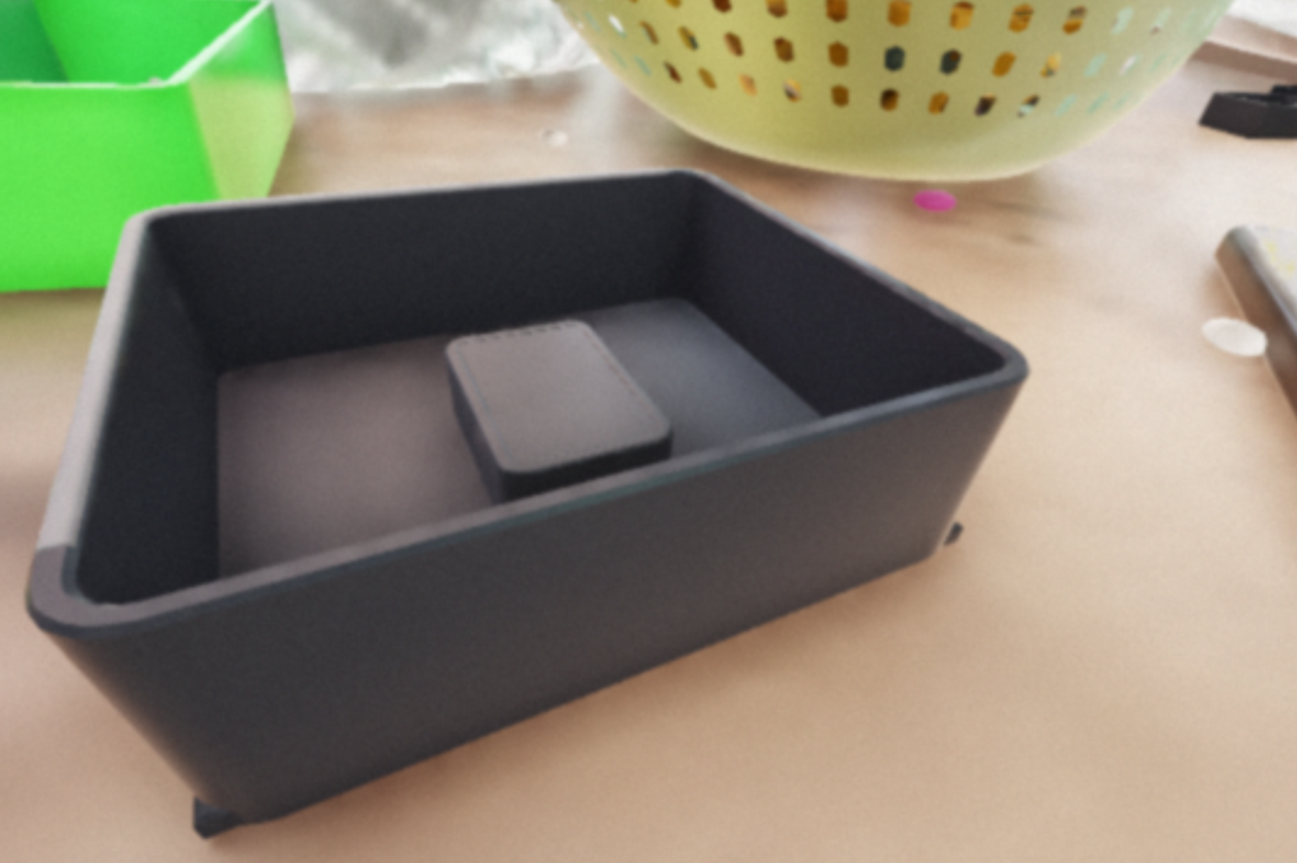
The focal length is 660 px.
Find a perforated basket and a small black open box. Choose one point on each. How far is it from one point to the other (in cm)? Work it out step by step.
Perforated basket: at (1078, 115), depth ~ 18.2 cm
Small black open box: at (230, 349), depth ~ 9.5 cm
Difference in the image plane ~ 19.5 cm
Depth difference = 18.2 - 9.5 = 8.7 cm
Total distance = sqrt(difference in the image plane**2 + depth difference**2) = sqrt(19.5**2 + 8.7**2) = 21.4 cm
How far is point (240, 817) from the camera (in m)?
0.051
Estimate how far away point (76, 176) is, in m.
0.107
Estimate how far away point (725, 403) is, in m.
0.098
